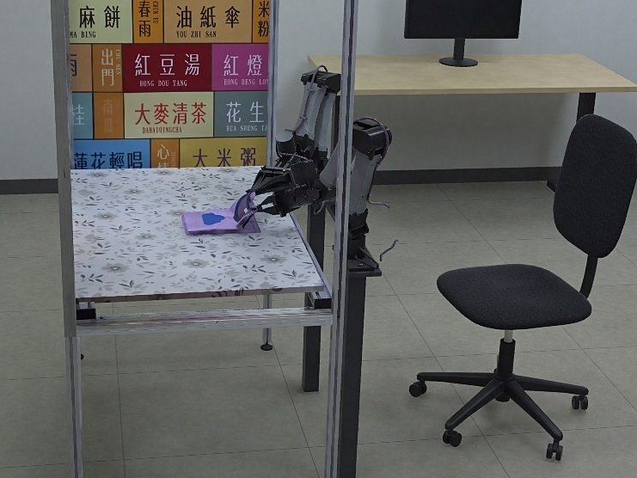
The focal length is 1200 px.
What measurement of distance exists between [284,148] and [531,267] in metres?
1.01

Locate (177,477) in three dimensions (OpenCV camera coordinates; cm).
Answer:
(-44.0, 74.4, 374.3)

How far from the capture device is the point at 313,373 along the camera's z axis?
4.28m

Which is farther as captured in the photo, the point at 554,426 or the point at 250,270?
the point at 554,426

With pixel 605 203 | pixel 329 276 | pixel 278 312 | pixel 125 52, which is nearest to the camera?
pixel 278 312

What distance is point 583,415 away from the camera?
420.9cm

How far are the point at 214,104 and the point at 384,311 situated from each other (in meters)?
1.25

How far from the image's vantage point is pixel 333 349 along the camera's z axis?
327.7cm

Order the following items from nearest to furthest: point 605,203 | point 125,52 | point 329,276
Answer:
point 605,203
point 125,52
point 329,276

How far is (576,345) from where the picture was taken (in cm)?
474.7

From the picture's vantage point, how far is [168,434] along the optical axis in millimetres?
3987

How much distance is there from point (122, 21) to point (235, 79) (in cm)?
44.4

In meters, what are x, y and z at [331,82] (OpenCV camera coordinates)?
(0.042, -0.509, 3.912)

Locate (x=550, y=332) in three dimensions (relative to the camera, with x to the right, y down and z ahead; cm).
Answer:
(93.8, 37.7, 485.2)

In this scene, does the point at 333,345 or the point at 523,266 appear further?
the point at 523,266

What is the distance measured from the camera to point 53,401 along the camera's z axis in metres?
4.17

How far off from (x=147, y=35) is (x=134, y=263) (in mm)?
1062

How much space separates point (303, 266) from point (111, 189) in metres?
0.90

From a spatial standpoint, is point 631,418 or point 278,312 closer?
point 278,312

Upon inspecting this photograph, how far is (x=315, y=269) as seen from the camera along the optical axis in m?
3.41

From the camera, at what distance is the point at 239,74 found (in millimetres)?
4239

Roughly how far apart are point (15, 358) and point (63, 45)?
1.92 metres

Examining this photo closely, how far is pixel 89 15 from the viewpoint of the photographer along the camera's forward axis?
4.07m
